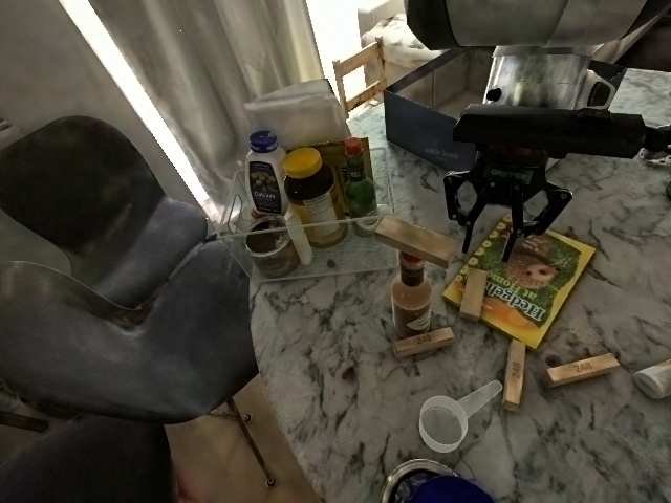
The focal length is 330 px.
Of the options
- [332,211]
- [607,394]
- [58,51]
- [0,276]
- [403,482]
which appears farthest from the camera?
[58,51]

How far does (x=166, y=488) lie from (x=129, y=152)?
3.433ft

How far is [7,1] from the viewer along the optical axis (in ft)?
3.004

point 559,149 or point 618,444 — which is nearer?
point 559,149

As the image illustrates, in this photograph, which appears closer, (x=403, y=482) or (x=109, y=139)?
(x=403, y=482)

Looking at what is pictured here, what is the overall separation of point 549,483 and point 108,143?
1396mm

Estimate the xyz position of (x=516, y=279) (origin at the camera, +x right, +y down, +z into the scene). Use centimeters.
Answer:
(25.5, 3.9, 46.0)

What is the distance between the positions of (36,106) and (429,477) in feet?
4.820

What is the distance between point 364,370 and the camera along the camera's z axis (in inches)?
16.87

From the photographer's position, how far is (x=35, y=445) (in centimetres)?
75.4

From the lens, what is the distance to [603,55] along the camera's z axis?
1515mm

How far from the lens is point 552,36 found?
0.769ft

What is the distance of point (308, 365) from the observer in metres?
0.446

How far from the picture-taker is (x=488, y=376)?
39.7 cm

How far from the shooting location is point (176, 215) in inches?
45.07

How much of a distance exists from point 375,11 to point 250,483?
2.075m

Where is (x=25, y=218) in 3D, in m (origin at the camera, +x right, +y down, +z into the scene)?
(-0.994, -0.106, 1.045)
